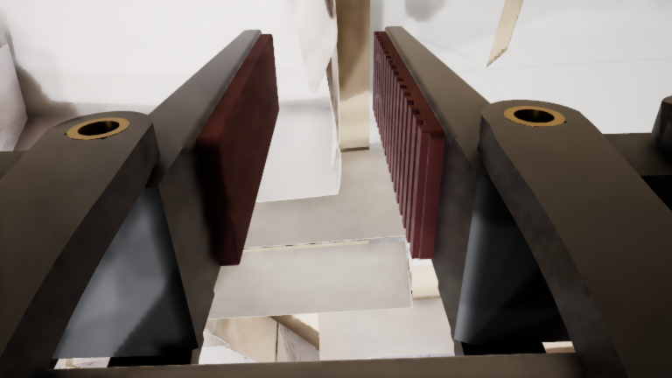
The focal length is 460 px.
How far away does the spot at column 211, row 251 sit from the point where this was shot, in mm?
65

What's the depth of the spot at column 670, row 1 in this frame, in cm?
14.0

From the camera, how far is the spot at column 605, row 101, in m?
0.176

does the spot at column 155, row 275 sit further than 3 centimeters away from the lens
yes

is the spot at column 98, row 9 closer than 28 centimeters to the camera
yes

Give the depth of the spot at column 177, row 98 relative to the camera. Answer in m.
0.071

